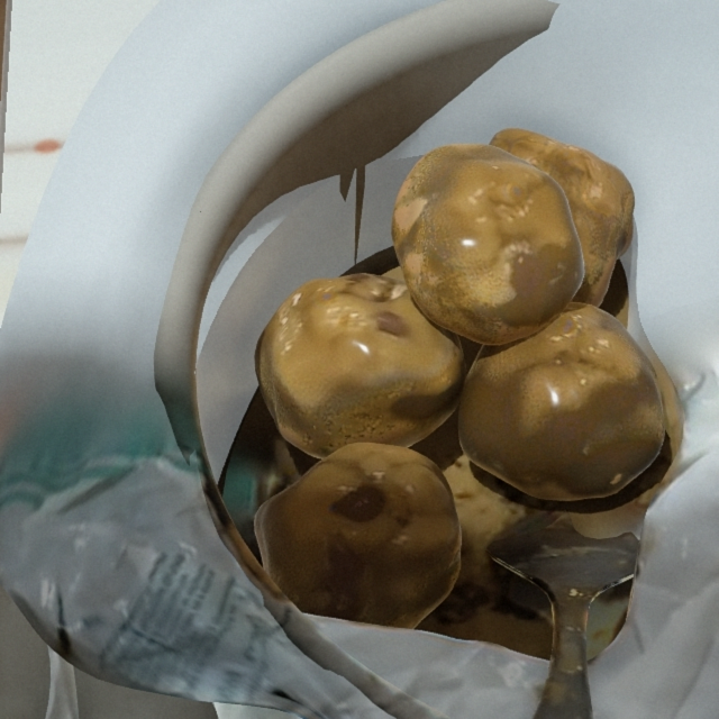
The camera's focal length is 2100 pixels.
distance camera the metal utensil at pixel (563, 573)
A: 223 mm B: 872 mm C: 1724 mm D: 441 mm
D
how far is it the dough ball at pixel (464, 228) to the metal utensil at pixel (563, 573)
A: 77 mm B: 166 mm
A
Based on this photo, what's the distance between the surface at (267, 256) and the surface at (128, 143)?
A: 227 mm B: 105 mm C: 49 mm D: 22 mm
C
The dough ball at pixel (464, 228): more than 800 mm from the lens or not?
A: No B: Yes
A
